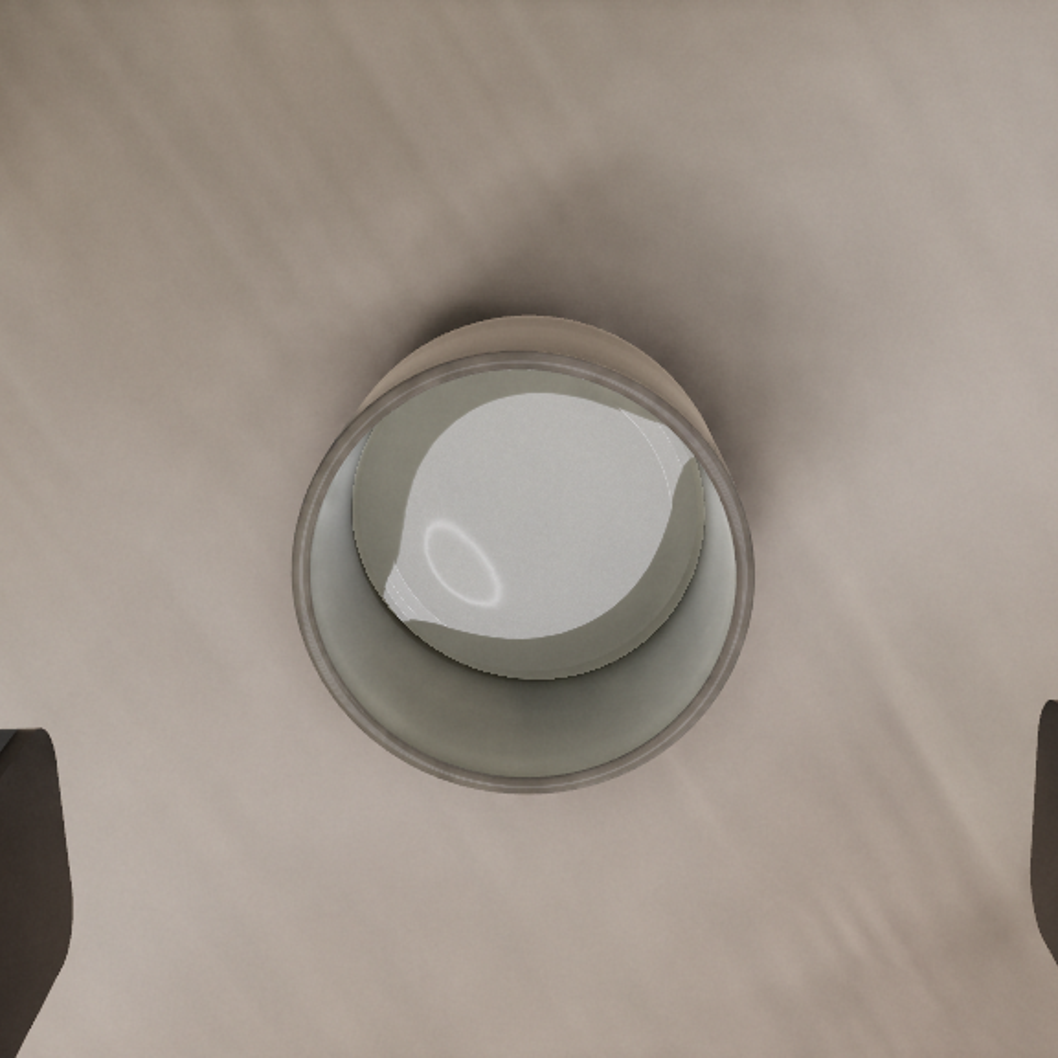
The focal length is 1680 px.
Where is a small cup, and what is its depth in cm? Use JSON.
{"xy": [482, 495], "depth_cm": 23.6}
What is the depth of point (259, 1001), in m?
0.269
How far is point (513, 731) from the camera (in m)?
0.226
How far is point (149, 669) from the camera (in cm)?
25.4
